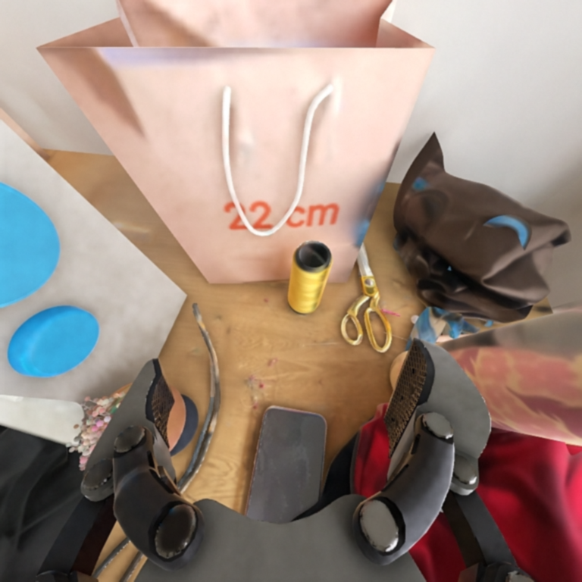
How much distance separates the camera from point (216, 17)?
17.5 cm

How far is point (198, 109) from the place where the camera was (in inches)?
5.85

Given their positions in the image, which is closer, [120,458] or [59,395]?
[120,458]

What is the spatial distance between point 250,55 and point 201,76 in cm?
3.2

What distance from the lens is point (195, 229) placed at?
0.802 feet

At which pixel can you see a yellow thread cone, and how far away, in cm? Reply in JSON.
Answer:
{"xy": [305, 280], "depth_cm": 23.2}

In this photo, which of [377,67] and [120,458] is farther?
[377,67]

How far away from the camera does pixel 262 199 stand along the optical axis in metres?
0.215

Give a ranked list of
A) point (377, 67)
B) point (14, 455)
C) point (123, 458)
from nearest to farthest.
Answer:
point (123, 458), point (377, 67), point (14, 455)

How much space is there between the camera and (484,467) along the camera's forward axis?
16.2 centimetres

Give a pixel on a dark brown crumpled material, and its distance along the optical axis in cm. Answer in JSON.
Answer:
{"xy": [448, 220], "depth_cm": 31.8}

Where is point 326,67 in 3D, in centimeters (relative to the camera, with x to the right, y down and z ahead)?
(2.2, -14.2, 13.7)

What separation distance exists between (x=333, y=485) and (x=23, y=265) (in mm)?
322

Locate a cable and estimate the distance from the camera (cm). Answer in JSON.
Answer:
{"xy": [212, 382], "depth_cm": 28.4}

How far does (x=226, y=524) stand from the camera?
52 mm

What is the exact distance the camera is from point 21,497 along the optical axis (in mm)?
212

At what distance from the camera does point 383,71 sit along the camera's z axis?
5.62 inches

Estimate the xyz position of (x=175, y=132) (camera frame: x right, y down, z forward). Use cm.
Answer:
(-8.5, -11.7, 16.0)

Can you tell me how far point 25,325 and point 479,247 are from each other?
45.3cm

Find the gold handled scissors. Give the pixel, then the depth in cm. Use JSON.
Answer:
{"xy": [369, 287], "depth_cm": 34.3}

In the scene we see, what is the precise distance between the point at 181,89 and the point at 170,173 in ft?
0.213

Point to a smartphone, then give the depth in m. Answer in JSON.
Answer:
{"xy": [286, 460], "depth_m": 0.250}
